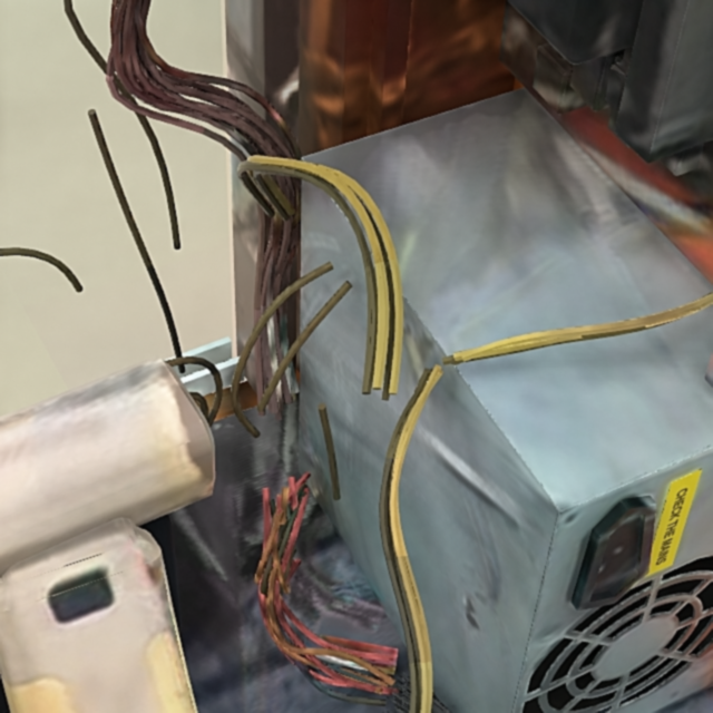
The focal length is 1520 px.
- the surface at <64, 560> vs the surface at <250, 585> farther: The surface at <250, 585>.
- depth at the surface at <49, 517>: 39 cm.
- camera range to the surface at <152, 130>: 47 cm.
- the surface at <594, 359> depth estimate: 39 cm.
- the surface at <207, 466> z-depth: 41 cm.
